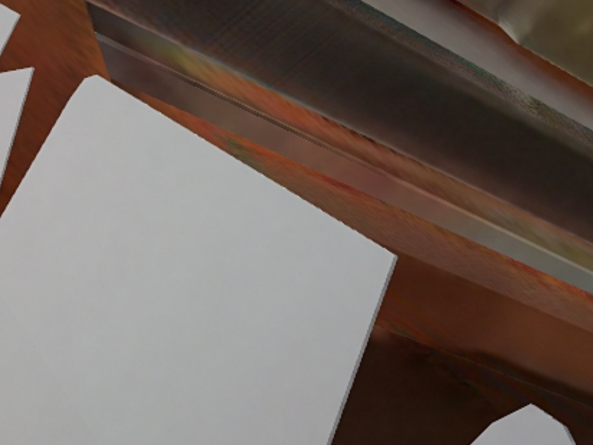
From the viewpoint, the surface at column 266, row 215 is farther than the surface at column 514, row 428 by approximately 3.7 centimeters.
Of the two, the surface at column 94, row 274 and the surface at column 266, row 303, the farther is the surface at column 94, row 274.
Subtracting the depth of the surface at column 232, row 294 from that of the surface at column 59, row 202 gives 4.8 centimeters.
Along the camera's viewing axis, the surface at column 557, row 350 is 47.0 centimeters out.
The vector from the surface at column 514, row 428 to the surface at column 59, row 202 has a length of 10.0 centimeters.
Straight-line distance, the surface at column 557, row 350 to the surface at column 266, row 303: 37.3 centimeters.
